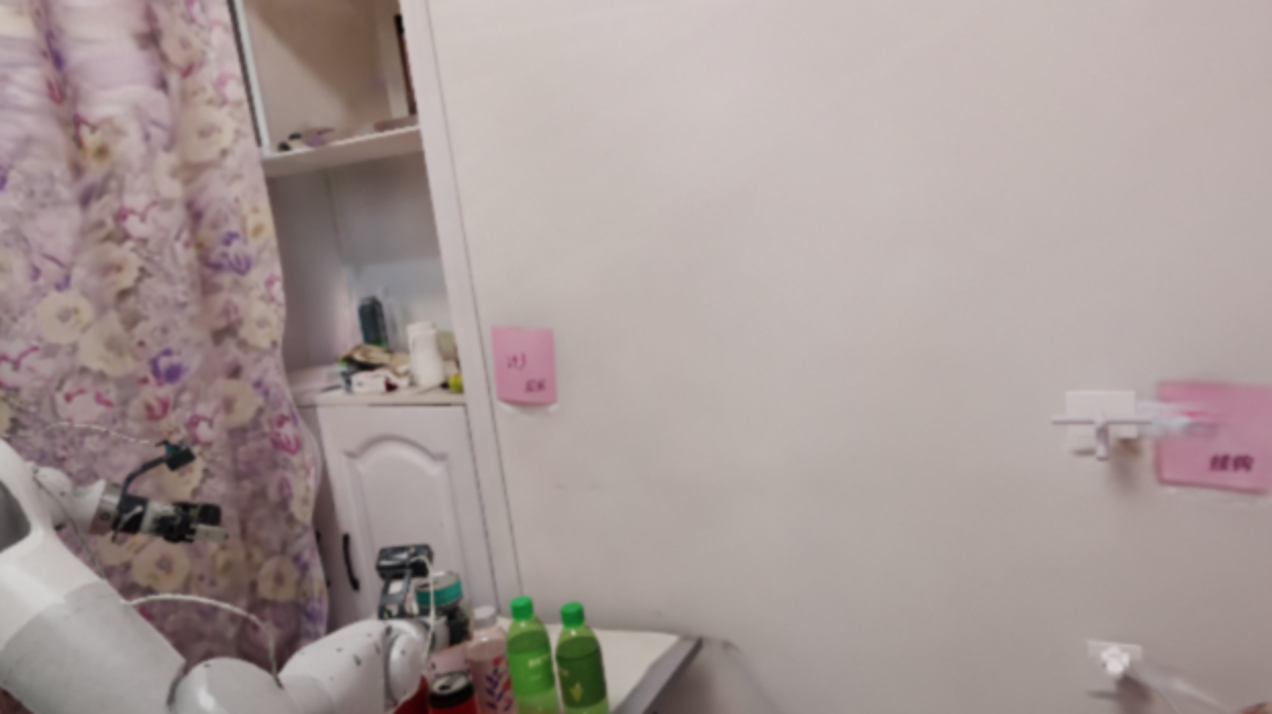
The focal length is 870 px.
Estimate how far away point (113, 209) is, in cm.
156.4
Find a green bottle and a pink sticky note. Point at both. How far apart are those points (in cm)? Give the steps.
Green bottle: at (519, 639), depth ≈ 125.2 cm
Pink sticky note: at (521, 382), depth ≈ 164.0 cm
Gap in the image plane ≈ 36.1 cm
Depth gap = 164.0 - 125.2 = 38.8 cm
Distance = √(gap in the image plane² + depth gap²) = √(36.1² + 38.8²) = 53.0 cm
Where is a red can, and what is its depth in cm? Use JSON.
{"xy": [462, 700], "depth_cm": 123.0}
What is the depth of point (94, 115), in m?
1.55
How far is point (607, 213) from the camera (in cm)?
149.9
